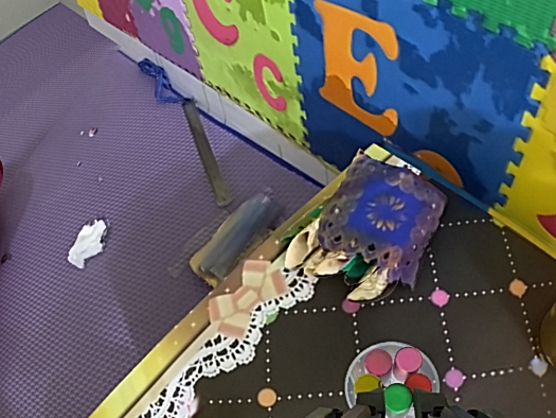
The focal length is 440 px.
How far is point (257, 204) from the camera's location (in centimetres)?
69.0

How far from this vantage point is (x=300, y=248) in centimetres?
35.9

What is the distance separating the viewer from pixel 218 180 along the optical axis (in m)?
0.802

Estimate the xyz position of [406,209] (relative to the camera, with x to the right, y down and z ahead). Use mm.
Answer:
(109, 0, 360)

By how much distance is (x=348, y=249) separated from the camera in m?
0.340

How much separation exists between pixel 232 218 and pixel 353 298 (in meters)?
0.392

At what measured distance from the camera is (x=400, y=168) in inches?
14.71

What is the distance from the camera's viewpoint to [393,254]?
1.117ft

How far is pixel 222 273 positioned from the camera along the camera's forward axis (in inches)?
25.34

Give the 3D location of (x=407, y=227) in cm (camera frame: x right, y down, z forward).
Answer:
(10.8, 1.5, 35.3)

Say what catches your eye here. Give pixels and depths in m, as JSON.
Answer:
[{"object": "white crumpled tissue", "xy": [91, 244], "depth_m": 0.752}, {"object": "purple patterned ornament", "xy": [350, 230], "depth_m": 0.350}]

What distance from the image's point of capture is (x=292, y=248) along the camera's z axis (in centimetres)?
36.1
